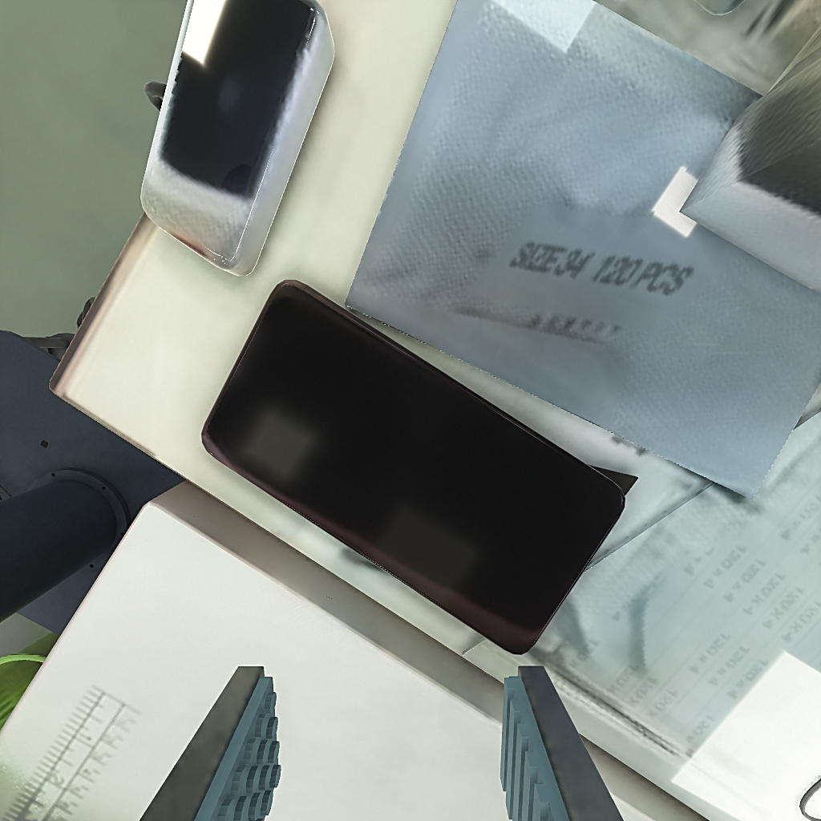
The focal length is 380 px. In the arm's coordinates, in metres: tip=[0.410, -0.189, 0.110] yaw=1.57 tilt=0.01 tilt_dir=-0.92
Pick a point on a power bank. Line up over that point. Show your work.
Power bank: pixel (218, 88)
Where the gripper would land: (402, 535)
Gap right in the picture ≈ -0.055 m
Gap up in the picture ≈ 0.148 m
Picture right, in the arm's axes = (cos(yaw), sin(yaw)) = (cos(1.57), sin(1.57)) = (0.001, 1.000)
Picture up, in the arm's axes = (-sin(yaw), cos(yaw)) = (-1.000, 0.001)
Move = gap right * picture right + gap up * picture up = -0.055 * (0.001, 1.000) + 0.148 * (-1.000, 0.001) = (-0.148, -0.055) m
Target = tip + move = (0.410, -0.189) + (-0.148, -0.055) = (0.262, -0.244) m
Distance to move = sqrt((-0.148)^2 + (-0.055)^2) = 0.158 m
Lined up before moving (within 0.02 m)? 0.158 >= 0.02, so no
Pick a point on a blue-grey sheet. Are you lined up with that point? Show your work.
Blue-grey sheet: pixel (503, 171)
Where the gripper would land: (402, 535)
Gap right in the picture ≈ 0.036 m
Gap up in the picture ≈ 0.132 m
Picture right, in the arm's axes = (cos(yaw), sin(yaw)) = (cos(1.57), sin(1.57)) = (0.001, 1.000)
Picture up, in the arm's axes = (-sin(yaw), cos(yaw)) = (-1.000, 0.001)
Move = gap right * picture right + gap up * picture up = 0.036 * (0.001, 1.000) + 0.132 * (-1.000, 0.001) = (-0.132, 0.036) m
Target = tip + move = (0.410, -0.189) + (-0.132, 0.036) = (0.278, -0.153) m
Distance to move = sqrt((-0.132)^2 + 0.036^2) = 0.137 m
Lined up (within 0.02 m)? 0.137 >= 0.02, so no
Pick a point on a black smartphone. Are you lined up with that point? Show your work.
Black smartphone: pixel (520, 552)
Where the gripper would land: (402, 535)
Gap right in the picture ≈ 0.045 m
Gap up in the picture ≈ -0.006 m
Picture right, in the arm's axes = (cos(yaw), sin(yaw)) = (cos(1.57), sin(1.57)) = (0.001, 1.000)
Picture up, in the arm's axes = (-sin(yaw), cos(yaw)) = (-1.000, 0.001)
Move = gap right * picture right + gap up * picture up = 0.045 * (0.001, 1.000) + (-0.006) * (-1.000, 0.001) = (0.006, 0.045) m
Target = tip + move = (0.410, -0.189) + (0.006, 0.045) = (0.416, -0.144) m
Distance to move = sqrt(0.006^2 + 0.045^2) = 0.045 m
Lined up (within 0.02 m)? 0.045 >= 0.02, so no
